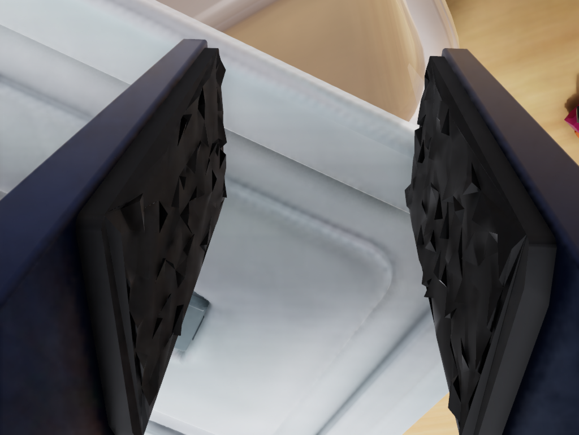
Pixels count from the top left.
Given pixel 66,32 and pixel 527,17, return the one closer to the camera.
Pixel 66,32.

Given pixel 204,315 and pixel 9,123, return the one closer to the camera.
Pixel 9,123.

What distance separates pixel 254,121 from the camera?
Approximately 145mm.

